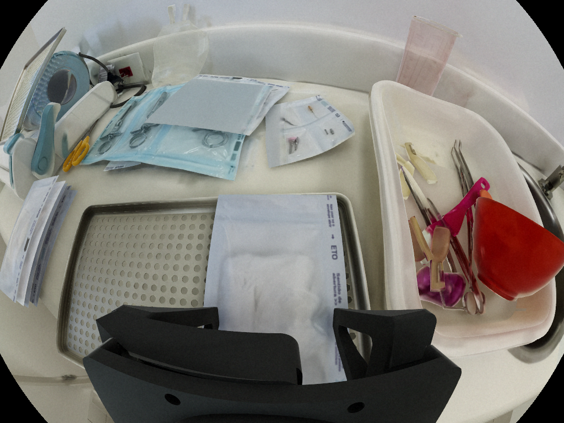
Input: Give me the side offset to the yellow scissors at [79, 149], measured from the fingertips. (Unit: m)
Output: Maybe 0.356 meters to the left.
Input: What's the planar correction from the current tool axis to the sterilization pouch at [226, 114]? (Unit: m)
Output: It's 0.067 meters to the left and 0.197 meters up in the gripper's frame.
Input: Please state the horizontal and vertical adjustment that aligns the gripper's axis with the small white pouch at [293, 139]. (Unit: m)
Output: In the gripper's frame, pointing the fingers straight at the small white pouch at [293, 139] calls for a shift of 0.018 meters to the right and 0.158 meters up.
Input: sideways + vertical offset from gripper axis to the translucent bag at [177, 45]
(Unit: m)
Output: The in-plane displacement from the gripper axis to the translucent bag at [177, 45] amounts to 0.187 meters to the left and 0.376 meters up.
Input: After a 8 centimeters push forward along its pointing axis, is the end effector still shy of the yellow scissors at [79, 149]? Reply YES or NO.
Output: YES.
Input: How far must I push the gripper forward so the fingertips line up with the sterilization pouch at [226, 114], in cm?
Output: Roughly 12.0 centimeters.
